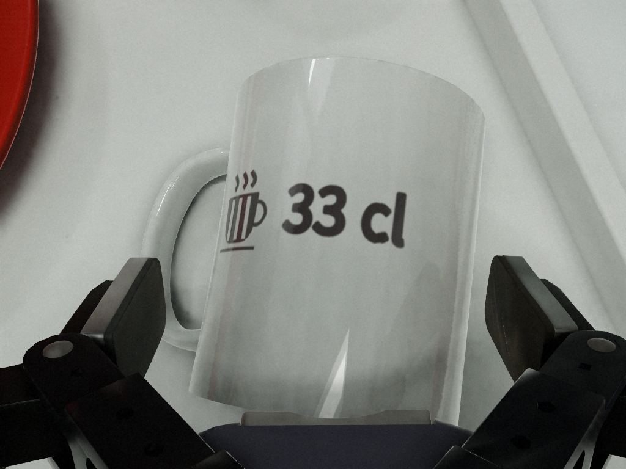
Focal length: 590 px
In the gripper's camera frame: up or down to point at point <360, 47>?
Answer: It's up.
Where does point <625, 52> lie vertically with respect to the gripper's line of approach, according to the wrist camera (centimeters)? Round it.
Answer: About 4 centimeters up.
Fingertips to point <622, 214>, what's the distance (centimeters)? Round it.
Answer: It's 12 centimeters.
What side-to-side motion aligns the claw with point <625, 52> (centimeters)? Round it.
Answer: Estimate: 13 centimeters to the right.
